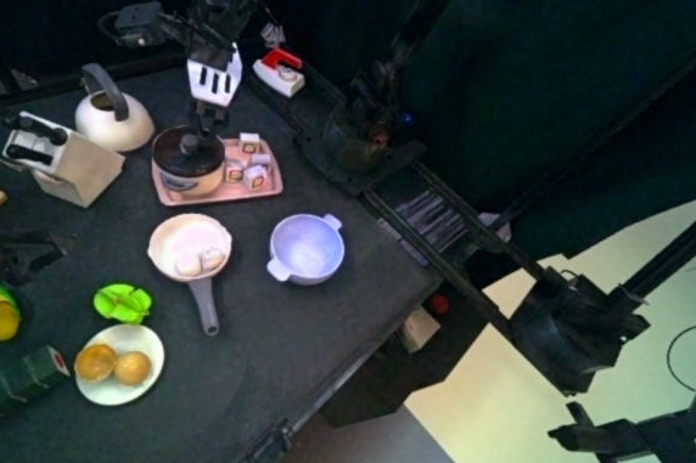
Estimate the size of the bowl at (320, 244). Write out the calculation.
Actual span ≈ 12.3 cm
Edges: (270, 249), (344, 249)
Apparent span = 344 - 270 = 74 px
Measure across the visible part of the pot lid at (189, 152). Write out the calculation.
Actual span ≈ 12.0 cm
Edges: (151, 152), (227, 152)
Apparent span = 227 - 151 = 76 px
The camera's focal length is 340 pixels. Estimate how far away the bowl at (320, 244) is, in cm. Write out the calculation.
Distance = focal length × actual span / apparent span = 340 × 12.3 / 74 = 56.5 cm
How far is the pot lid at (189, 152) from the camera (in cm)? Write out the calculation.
Distance = focal length × actual span / apparent span = 340 × 12.0 / 76 = 53.7 cm
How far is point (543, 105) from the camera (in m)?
0.56
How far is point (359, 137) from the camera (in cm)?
63.4
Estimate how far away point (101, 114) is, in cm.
56.5
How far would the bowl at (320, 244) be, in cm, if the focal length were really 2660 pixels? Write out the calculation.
Distance = focal length × actual span / apparent span = 2660 × 12.3 / 74 = 442.1 cm
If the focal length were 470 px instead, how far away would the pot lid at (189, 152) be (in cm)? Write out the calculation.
Distance = focal length × actual span / apparent span = 470 × 12.0 / 76 = 74.2 cm
